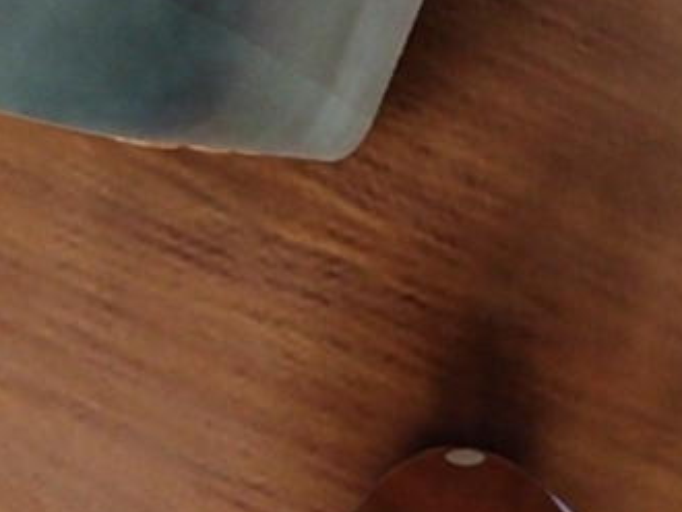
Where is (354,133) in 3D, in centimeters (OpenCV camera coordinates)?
(0.3, -2.2, 13.7)

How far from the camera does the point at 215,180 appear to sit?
190mm

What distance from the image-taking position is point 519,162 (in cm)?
17.9

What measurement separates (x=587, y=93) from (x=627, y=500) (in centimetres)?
9.4

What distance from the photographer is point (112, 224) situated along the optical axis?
0.195 meters

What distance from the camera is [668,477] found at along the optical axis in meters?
0.181

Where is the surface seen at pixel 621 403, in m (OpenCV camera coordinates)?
(0.065, 0.034, 0.181)

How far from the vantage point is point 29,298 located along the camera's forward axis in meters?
0.200

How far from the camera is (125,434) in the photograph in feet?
0.655

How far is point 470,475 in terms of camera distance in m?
0.156

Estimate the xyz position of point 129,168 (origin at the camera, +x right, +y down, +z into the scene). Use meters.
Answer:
(-0.049, -0.021, 0.193)

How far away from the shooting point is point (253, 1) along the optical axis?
0.060 metres

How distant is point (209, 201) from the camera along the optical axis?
0.627 feet
